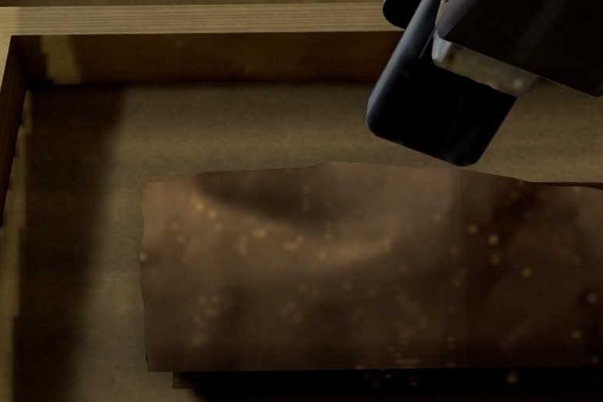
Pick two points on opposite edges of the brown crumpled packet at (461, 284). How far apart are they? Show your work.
Physical size ~ 4.1 cm
Edge pixels: (460, 168), (462, 384)
Size in pixels = sqrt((462 - 460)**2 + (384 - 168)**2) = 216 px
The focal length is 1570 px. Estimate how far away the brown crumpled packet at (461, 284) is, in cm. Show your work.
Depth = focal length * physical size / size in pixels = 1570 * 4.1 / 216 = 29.8 cm
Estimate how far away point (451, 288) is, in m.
0.292
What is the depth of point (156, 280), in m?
0.294
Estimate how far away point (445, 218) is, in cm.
29.9
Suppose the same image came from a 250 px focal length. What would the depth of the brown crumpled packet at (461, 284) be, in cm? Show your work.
Depth = focal length * physical size / size in pixels = 250 * 4.1 / 216 = 4.7 cm
